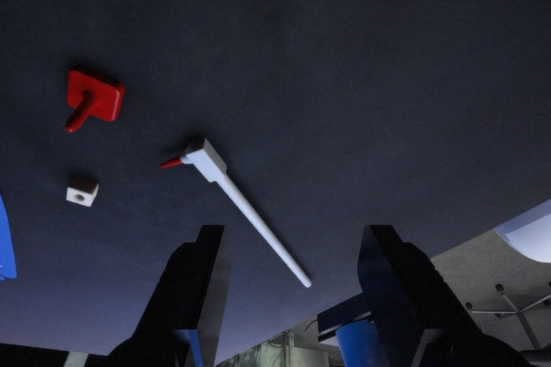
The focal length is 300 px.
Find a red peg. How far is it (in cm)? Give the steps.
Location: (84, 93)
Edges: (67, 97), (121, 100)
Size in the image = √((121 − 67)² + (100 − 97)²) = 54 px
Real size ≈ 2.8 cm
Distance from the camera = focal length × real size / size in the image = 300 × 2.8 / 54 = 15.6 cm
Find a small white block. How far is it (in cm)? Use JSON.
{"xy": [80, 186], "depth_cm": 21.4}
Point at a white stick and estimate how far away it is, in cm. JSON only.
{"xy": [201, 146], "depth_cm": 18.4}
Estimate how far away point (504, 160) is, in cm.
20.5
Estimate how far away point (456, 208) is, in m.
0.245
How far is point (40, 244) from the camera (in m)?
0.292
